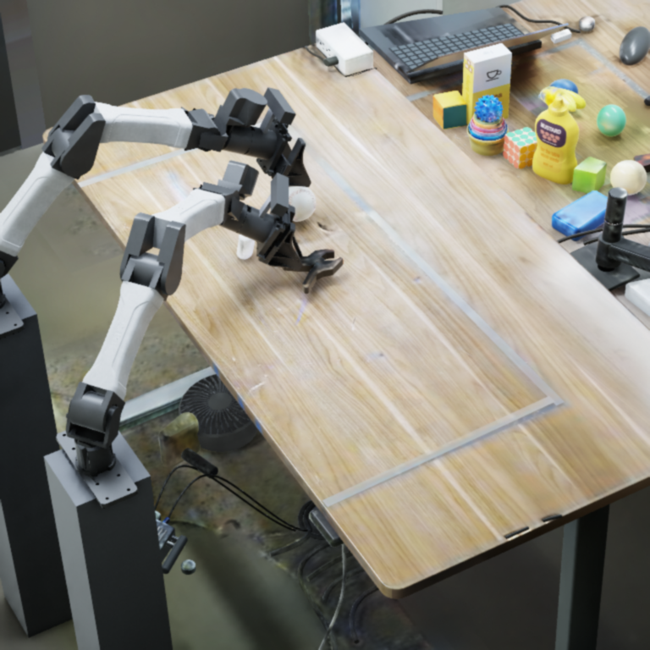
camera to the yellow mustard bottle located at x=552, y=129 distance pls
12.8 ft

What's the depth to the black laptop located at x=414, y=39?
14.3 ft

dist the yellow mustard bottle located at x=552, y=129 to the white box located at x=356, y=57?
1.7 ft

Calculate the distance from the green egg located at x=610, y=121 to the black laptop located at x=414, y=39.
1.8 ft

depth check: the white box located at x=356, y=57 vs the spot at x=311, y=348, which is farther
The white box located at x=356, y=57

